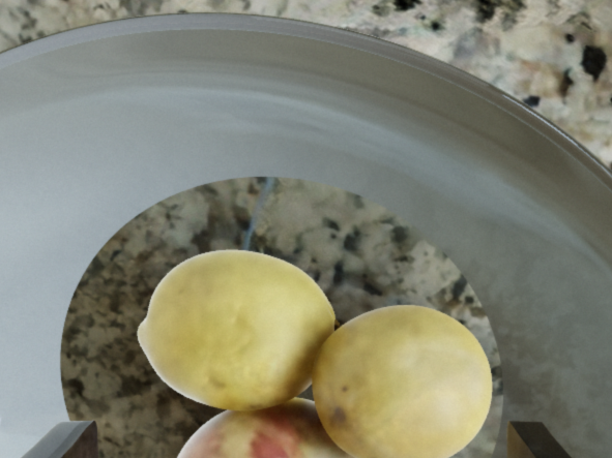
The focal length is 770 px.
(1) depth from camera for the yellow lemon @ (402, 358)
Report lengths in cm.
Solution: 24.3
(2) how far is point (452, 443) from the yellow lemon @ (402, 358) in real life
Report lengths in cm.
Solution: 3.5
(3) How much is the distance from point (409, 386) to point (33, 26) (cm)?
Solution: 19.5
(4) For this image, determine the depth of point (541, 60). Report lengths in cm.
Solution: 27.5
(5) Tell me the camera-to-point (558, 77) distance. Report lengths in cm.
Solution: 27.6
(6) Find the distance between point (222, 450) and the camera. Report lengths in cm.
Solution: 26.2
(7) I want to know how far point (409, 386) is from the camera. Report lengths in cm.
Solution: 24.0
